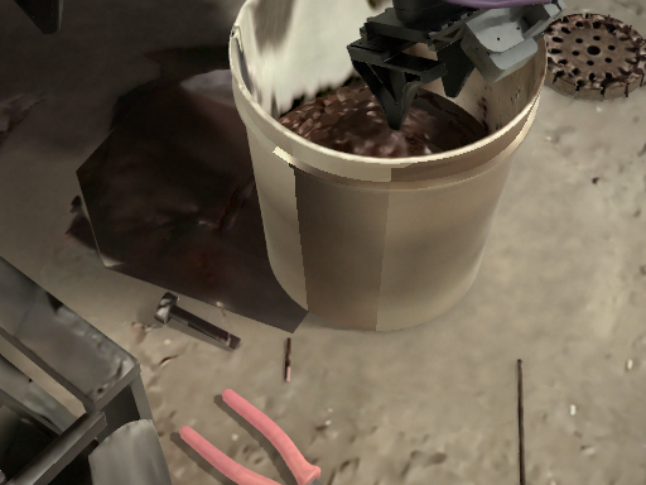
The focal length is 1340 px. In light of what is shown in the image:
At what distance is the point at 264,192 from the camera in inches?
44.05

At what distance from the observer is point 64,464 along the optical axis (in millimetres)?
907

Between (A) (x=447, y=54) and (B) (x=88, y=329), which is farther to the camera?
(A) (x=447, y=54)

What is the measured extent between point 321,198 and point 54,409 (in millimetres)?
297

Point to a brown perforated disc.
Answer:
(596, 66)

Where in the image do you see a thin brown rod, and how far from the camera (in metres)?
[521,426], 1.136 metres

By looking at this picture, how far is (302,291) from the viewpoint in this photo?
3.896 feet

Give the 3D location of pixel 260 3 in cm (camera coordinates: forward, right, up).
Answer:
(110.6, -5.2, 19.8)

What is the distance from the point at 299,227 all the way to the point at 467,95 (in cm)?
22.2

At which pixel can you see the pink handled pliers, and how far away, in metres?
(305, 471), 1.090 metres

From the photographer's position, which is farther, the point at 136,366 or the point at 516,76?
the point at 516,76

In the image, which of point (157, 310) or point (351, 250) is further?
point (157, 310)

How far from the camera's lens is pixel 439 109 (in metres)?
1.194

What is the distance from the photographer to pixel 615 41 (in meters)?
1.417

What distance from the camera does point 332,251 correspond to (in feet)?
3.619

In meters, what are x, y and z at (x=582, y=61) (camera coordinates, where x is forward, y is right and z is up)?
(1.397, 0.271, 0.189)

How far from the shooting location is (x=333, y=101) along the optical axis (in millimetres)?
1173

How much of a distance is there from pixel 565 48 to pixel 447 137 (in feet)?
1.030

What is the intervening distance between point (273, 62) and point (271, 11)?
53 mm

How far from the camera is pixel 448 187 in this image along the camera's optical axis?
40.02 inches
